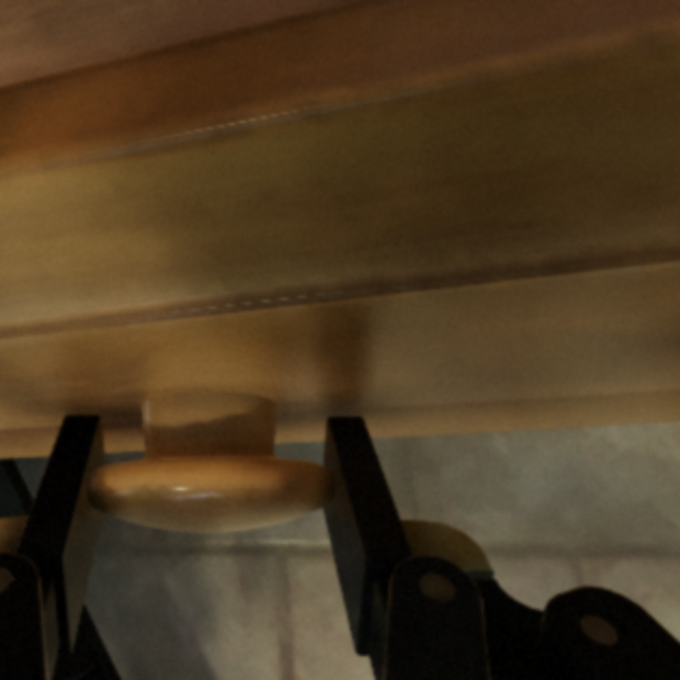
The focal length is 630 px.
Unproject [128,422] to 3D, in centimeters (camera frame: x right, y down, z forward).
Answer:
(-4.7, 1.7, 13.4)

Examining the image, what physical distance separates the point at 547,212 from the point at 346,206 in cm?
1.9

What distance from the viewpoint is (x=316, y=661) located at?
2.454ft

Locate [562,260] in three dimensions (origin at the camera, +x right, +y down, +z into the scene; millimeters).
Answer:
(22, -9, 70)

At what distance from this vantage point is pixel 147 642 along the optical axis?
0.77 metres

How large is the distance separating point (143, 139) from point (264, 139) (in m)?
0.01

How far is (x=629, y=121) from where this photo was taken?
5.4cm

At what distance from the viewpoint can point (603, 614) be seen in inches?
3.71

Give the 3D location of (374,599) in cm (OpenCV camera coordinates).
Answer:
(0.3, 3.7, 10.2)

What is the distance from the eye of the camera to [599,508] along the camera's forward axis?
76.5 cm

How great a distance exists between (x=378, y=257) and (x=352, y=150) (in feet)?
0.06

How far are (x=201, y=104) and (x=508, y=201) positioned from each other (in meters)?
0.03

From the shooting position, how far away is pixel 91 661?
2.095 feet

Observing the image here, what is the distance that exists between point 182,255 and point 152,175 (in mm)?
13

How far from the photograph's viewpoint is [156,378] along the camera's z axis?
0.10 metres

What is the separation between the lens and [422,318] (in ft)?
0.27

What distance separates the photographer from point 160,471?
9.8 centimetres
